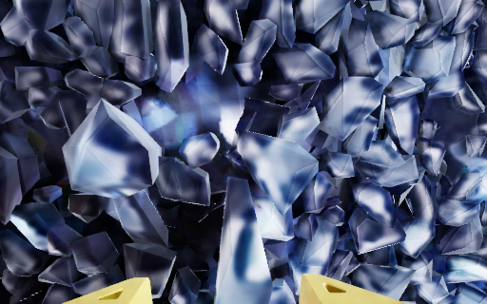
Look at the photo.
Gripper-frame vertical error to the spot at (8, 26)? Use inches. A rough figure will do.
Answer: Up: 3 in
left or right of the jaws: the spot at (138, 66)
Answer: Left
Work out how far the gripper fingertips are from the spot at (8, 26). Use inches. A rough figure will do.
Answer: 5 in
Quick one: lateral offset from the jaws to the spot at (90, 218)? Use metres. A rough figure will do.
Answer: Left: 0.06 m
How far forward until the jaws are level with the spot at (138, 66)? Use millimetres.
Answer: 37 mm
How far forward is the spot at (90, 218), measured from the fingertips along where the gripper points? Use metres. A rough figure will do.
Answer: 0.03 m
